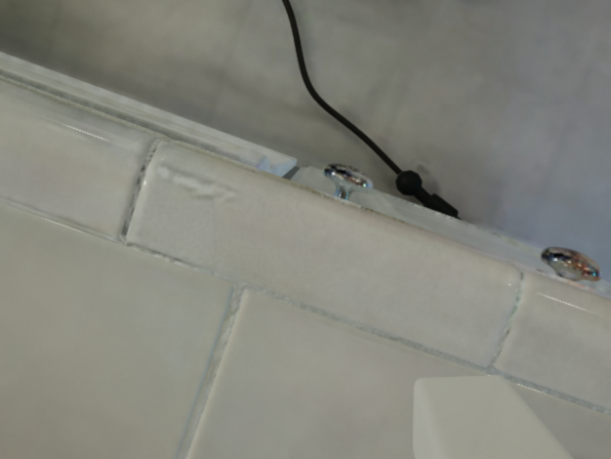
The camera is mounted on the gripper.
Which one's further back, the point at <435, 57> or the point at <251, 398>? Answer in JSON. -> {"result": "point at <435, 57>"}
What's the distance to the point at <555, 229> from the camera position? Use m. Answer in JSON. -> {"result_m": 1.30}
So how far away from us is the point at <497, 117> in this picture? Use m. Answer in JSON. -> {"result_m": 1.29}
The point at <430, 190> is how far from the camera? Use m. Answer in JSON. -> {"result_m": 1.30}
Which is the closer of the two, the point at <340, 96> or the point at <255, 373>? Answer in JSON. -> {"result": "point at <255, 373>"}
